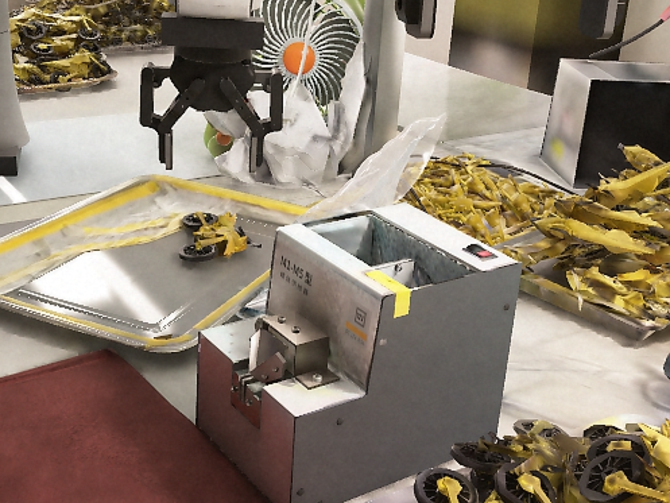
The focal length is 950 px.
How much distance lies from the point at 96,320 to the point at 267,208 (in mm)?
283

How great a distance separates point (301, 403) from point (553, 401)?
10.20 inches

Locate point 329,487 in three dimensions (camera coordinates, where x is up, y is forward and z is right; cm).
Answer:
(-14.7, 59.3, -0.3)

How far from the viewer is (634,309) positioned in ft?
2.681

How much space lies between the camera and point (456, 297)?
59.7 centimetres

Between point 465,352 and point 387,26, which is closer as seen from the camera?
point 465,352

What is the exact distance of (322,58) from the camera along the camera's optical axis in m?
1.250

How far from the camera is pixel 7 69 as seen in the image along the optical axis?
1136mm

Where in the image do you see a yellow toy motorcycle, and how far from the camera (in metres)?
(229,243), 0.931 metres

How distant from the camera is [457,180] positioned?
3.556 ft

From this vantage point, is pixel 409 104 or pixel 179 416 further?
pixel 409 104

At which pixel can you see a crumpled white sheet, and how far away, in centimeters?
(345,150), 113.4 centimeters

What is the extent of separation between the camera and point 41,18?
1.623m

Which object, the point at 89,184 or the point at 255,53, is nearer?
the point at 89,184

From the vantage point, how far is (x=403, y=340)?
0.584 m

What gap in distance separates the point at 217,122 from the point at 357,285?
0.637m

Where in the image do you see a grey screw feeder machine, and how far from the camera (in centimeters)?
(414, 366), 59.8 centimeters

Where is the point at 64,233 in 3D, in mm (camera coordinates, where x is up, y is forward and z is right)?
(18, 955, -273)

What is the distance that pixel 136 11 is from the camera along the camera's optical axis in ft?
6.155

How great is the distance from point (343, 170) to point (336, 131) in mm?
53
